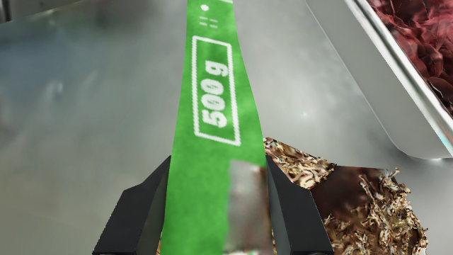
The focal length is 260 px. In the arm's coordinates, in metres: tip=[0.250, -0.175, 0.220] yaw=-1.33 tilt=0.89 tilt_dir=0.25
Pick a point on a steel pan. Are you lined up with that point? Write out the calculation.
Steel pan: at (378, 55)
Spot straight below the gripper: (223, 191)
Error right in the picture ≈ 0.148 m
Error up in the picture ≈ 0.118 m
Picture right, in the arm's axes = (cos(yaw), sin(yaw)) = (cos(-1.33), sin(-1.33)) = (0.238, -0.971)
Picture up, in the arm's axes = (-sin(yaw), cos(yaw)) = (0.971, 0.238)
Move = error right × picture right + error up × picture up = 0.148 × (0.238, -0.971) + 0.118 × (0.971, 0.238) = (0.150, -0.116) m
Target = tip + move = (0.250, -0.175) + (0.150, -0.116) = (0.400, -0.291) m
Distance to move = √(0.150² + (-0.116)²) = 0.190 m
Lined up (within 0.02 m)? 0.190 ≥ 0.02, so no
